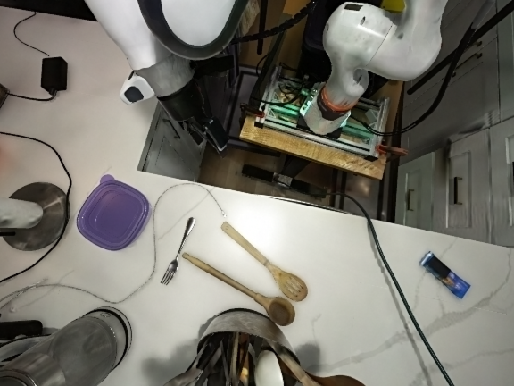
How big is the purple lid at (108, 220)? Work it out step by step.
Actual span ≈ 17.2 cm
Edges: (94, 243), (132, 186)
Apparent span = sqrt((132 - 94)^2 + (243 - 186)^2) = 69 px
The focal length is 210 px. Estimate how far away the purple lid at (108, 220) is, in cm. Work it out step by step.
Depth = focal length * actual span / apparent span = 210 * 17.2 / 69 = 52.3 cm
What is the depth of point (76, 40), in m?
0.724
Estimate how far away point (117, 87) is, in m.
0.688
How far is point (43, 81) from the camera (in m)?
0.659
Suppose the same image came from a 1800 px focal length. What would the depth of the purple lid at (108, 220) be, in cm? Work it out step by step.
Depth = focal length * actual span / apparent span = 1800 * 17.2 / 69 = 448.7 cm
